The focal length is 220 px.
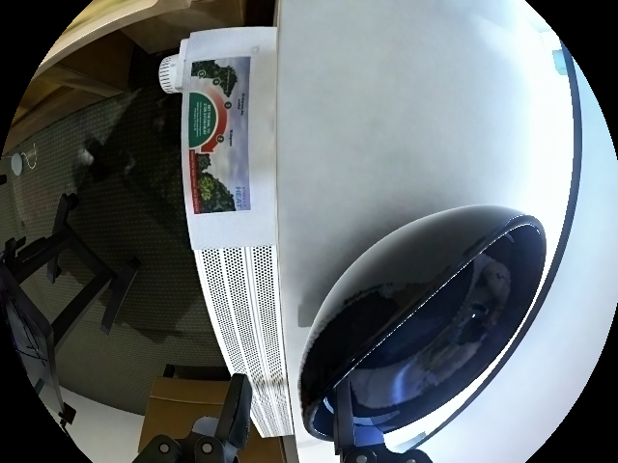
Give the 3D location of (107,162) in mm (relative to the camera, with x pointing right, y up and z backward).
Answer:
(-884, 303, -634)

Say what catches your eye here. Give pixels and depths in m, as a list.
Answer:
- dark blue bowl [461, 303]: 0.157 m

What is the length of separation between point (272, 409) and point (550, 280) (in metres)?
0.677

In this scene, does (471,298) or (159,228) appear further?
(159,228)

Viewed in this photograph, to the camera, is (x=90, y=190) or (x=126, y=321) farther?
(x=126, y=321)

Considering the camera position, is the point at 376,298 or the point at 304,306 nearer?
the point at 376,298

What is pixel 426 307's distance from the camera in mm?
145

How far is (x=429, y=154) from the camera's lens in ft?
0.387

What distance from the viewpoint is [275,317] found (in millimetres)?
338

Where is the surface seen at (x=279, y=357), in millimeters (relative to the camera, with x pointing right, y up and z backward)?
(-57, -245, -374)

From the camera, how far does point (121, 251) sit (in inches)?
30.51

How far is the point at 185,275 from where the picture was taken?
889 millimetres

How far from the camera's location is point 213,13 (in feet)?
1.204

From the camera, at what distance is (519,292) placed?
113 millimetres

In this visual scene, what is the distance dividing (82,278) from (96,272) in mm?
320

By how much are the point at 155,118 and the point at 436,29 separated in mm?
947

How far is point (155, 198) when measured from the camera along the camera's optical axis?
29.49 inches

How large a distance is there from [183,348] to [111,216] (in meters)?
0.853
